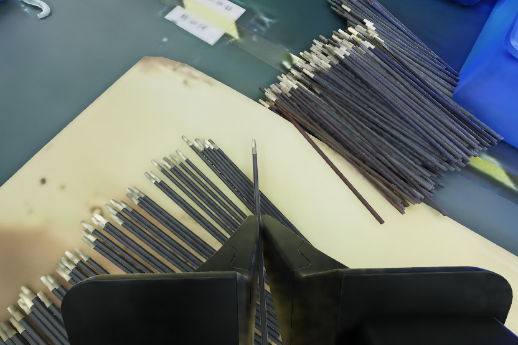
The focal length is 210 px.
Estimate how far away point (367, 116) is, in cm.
16.8
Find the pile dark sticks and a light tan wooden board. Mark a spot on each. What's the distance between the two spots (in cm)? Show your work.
Pile dark sticks: at (426, 94), depth ≈ 17.5 cm
Light tan wooden board: at (145, 123), depth ≈ 15.9 cm
Difference in the image plane ≈ 22.9 cm
Depth difference = 17.5 − 15.9 = 1.6 cm
Straight-line distance = √(difference in the image plane² + depth difference²) = √(22.9² + 1.6²) = 23.0 cm
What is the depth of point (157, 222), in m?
0.14
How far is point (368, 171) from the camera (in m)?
0.15
